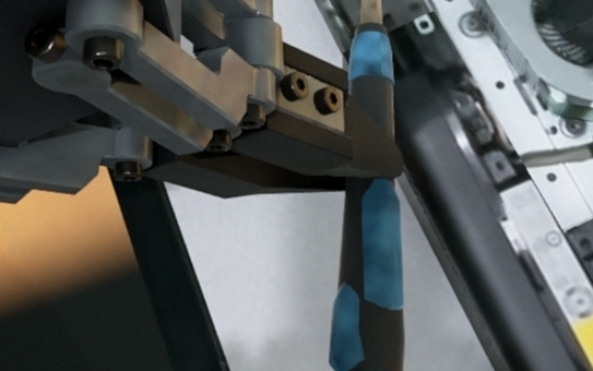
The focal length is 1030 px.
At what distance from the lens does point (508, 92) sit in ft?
1.107

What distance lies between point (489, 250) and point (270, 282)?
68 millimetres

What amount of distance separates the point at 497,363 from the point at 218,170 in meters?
0.126

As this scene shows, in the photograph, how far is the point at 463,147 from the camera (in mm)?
320

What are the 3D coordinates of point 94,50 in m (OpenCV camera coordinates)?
(-0.026, -0.018, 0.136)

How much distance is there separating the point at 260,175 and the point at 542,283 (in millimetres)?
115

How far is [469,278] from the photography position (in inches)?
12.00

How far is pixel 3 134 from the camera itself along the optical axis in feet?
0.611

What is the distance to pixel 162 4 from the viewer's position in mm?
141

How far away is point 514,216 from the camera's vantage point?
1.020 ft

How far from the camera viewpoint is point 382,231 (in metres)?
0.233

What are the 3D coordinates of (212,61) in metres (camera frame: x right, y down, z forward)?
(-0.014, -0.020, 0.166)

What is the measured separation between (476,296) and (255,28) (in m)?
0.148

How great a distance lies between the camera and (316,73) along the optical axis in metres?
0.209

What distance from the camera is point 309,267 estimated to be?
1.062ft

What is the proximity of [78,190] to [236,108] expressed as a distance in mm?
45

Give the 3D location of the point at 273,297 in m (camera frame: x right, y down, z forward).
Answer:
(-0.007, 0.034, 0.321)
